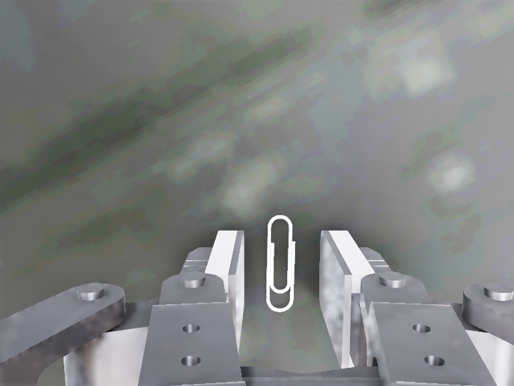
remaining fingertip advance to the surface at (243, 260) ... 0.6 cm
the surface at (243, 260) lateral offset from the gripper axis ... Left: 1.1 cm
